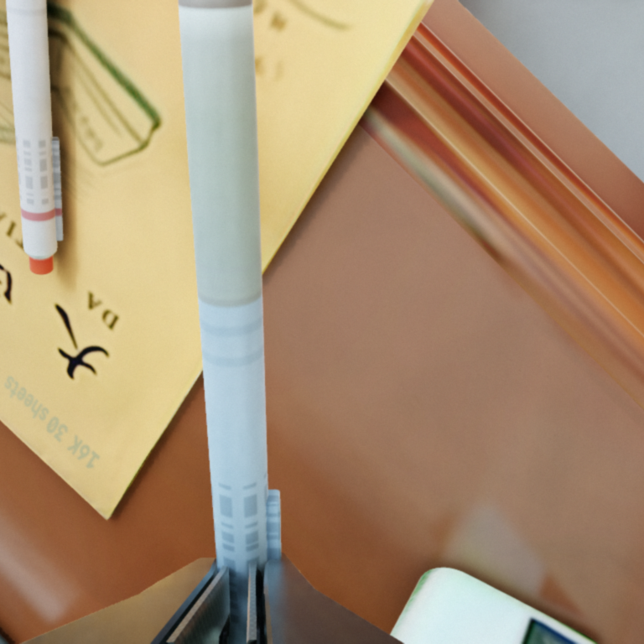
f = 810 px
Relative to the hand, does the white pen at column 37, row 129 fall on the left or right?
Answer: left
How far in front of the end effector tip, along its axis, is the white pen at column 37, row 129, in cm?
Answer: 11.8
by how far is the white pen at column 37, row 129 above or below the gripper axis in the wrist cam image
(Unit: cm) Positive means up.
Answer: 8.5
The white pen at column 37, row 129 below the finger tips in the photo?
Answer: no
